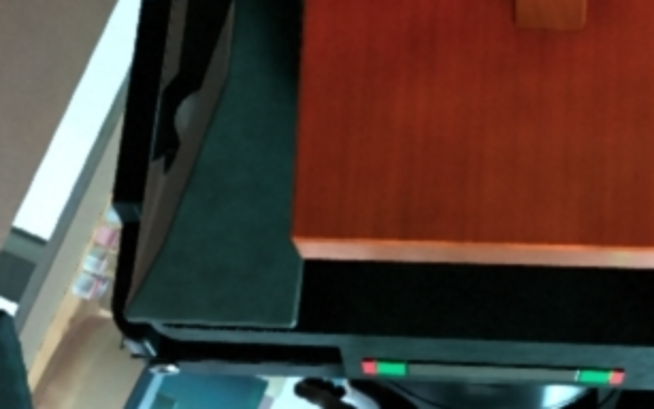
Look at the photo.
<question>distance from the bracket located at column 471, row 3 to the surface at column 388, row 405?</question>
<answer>Approx. 0.114 m.</answer>
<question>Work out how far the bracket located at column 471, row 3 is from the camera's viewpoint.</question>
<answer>Approx. 0.116 m.</answer>
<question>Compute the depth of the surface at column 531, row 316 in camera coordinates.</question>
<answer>Approx. 0.174 m.</answer>
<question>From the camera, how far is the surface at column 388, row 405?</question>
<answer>Approx. 0.220 m.</answer>
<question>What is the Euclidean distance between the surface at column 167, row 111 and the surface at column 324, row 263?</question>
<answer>Approx. 0.027 m.</answer>
